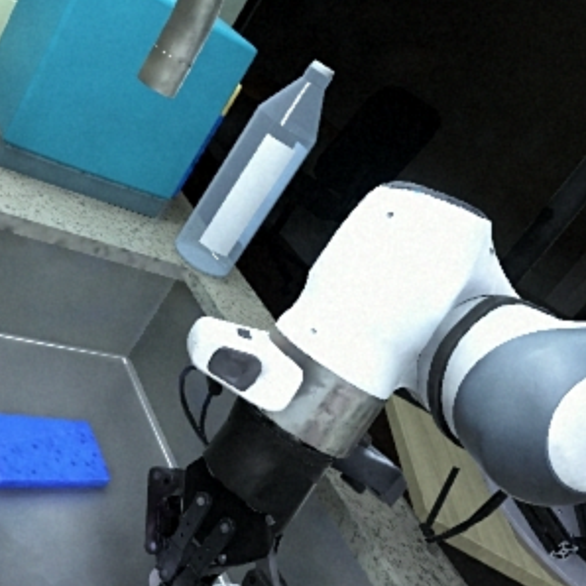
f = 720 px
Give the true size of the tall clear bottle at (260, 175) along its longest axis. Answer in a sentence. The real-world length of the tall clear bottle at (260, 175) comes to approximately 258 mm.
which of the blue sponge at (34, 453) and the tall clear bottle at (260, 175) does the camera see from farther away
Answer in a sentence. Comparing the tall clear bottle at (260, 175) and the blue sponge at (34, 453), the more distant object is the tall clear bottle.
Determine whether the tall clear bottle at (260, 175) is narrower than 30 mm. No.
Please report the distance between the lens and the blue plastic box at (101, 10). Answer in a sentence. From the lens, the blue plastic box at (101, 10) is about 707 mm away.
